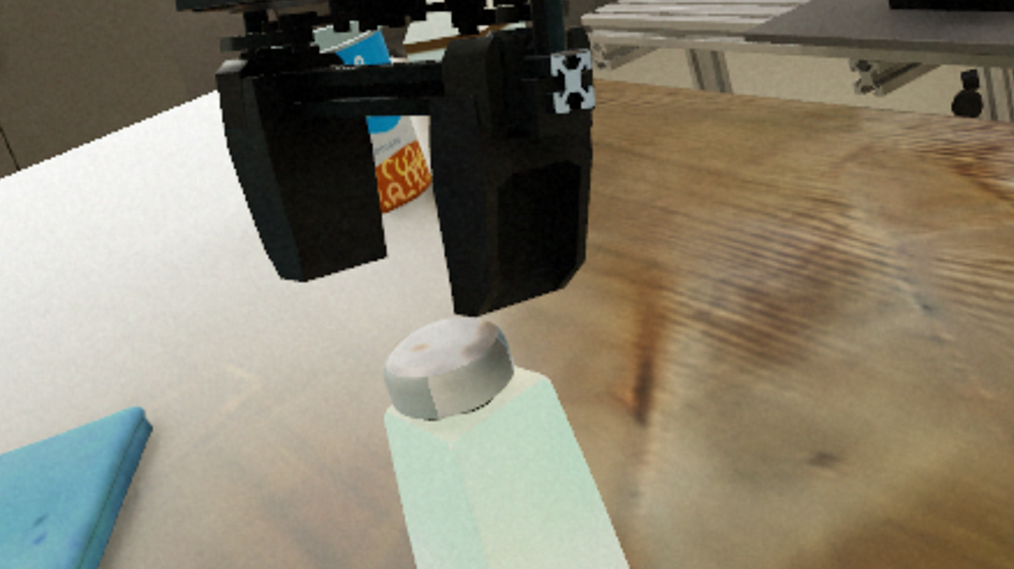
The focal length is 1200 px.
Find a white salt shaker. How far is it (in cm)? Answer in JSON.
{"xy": [473, 484], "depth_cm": 24.6}
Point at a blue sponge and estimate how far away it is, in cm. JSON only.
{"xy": [1, 514], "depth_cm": 37.9}
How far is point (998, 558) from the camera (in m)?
0.25
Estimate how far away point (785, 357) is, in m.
0.34
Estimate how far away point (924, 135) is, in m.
0.46
